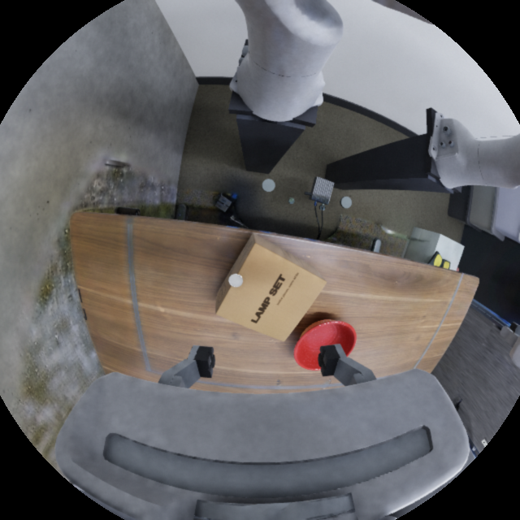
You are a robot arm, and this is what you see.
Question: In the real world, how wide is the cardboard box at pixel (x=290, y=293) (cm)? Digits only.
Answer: 16.4

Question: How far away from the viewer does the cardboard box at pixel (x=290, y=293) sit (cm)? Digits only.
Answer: 35.1

